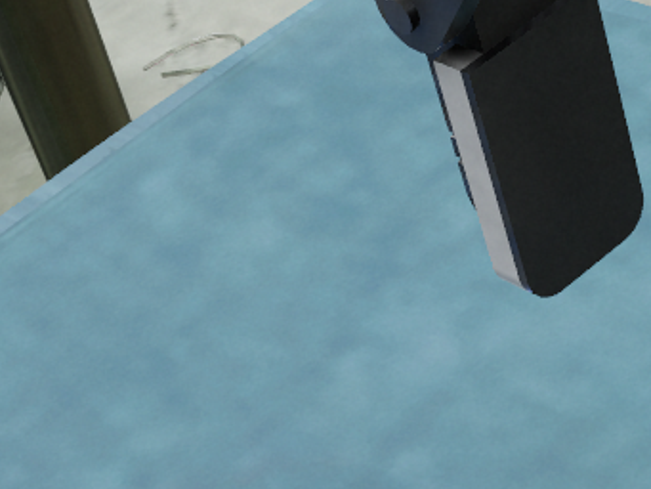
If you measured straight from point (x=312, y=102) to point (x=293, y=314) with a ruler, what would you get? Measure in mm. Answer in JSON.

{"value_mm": 138}

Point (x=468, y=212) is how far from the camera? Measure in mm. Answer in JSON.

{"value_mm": 844}

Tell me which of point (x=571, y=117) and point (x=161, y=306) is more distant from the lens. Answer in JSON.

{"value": "point (x=161, y=306)"}

